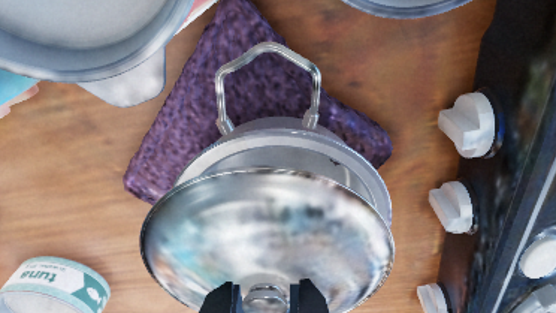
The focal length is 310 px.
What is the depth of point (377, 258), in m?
0.114
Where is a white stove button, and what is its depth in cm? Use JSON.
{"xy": [534, 258], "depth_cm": 15.5}
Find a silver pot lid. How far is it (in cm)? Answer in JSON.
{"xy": [251, 235], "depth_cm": 10.1}
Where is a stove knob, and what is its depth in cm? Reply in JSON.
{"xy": [468, 117], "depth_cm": 13.5}
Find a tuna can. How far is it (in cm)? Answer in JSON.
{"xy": [47, 291], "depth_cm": 20.3}
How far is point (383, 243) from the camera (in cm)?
11.2
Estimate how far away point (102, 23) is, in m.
0.064
